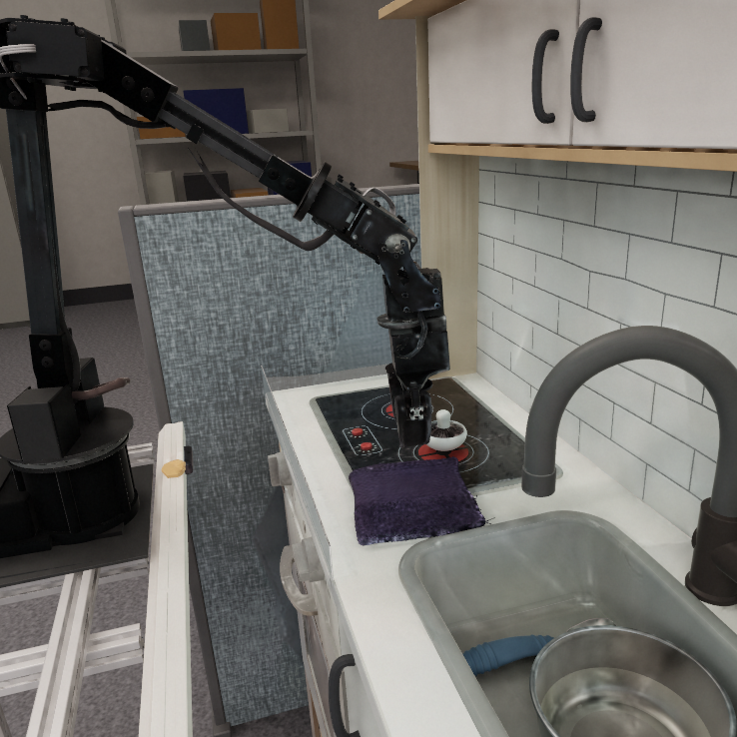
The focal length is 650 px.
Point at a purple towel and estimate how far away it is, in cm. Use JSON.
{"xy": [432, 495], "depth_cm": 56.8}
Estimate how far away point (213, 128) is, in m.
0.468
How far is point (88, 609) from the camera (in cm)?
48.9
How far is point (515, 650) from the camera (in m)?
0.476
